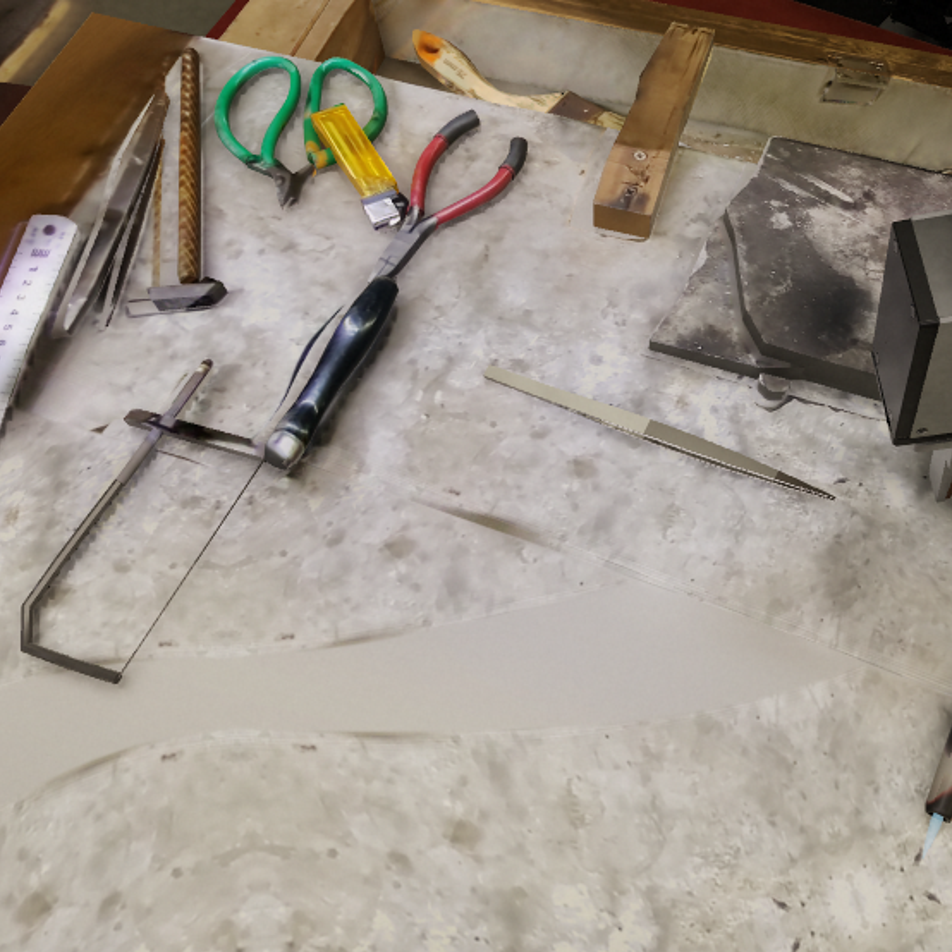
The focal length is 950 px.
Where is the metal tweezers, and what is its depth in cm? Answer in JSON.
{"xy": [636, 423], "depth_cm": 48.2}
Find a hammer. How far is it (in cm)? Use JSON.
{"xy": [189, 236], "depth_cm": 53.2}
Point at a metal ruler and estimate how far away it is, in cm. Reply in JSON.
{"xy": [18, 315], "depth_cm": 51.5}
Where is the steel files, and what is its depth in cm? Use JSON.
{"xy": [134, 152], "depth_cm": 56.9}
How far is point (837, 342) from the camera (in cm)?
48.4
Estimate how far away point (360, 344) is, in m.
0.494
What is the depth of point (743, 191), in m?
0.530
